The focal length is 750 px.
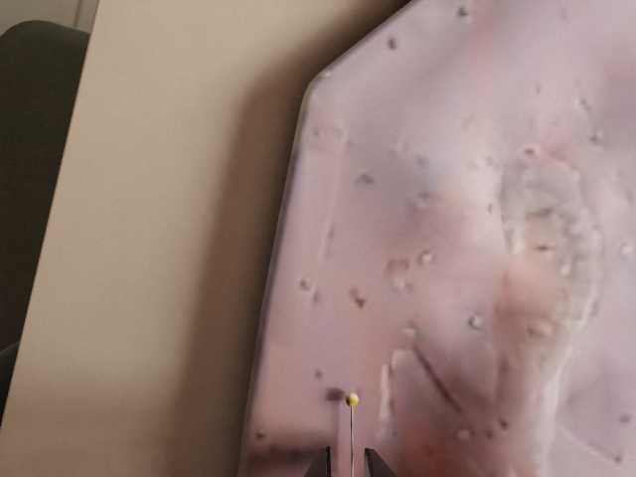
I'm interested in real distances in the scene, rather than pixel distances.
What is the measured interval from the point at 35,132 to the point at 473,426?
30.92 inches

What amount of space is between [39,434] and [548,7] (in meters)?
0.19

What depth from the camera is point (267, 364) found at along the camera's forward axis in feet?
0.65

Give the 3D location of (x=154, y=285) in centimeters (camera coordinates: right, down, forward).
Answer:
(-4.8, 1.4, 22.0)

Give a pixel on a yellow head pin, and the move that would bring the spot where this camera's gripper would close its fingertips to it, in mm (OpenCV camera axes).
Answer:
[353, 400], offset (2, -14, -2)

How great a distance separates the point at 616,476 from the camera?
0.18 m

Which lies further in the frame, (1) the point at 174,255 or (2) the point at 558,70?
(1) the point at 174,255

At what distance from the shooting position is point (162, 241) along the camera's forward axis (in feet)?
0.71

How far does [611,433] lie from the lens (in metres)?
0.18

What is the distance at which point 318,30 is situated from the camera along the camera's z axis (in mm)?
204

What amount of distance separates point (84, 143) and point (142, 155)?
0.68 inches

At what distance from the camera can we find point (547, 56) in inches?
7.09

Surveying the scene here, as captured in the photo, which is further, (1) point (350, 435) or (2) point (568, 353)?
(1) point (350, 435)

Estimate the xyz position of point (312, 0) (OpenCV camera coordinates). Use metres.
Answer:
(-0.001, -0.065, 0.203)

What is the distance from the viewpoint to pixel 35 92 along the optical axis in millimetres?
854

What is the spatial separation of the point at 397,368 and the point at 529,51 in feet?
0.28

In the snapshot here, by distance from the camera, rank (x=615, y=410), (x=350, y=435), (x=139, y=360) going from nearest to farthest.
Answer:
(x=615, y=410) < (x=350, y=435) < (x=139, y=360)

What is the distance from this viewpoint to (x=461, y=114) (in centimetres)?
18.4
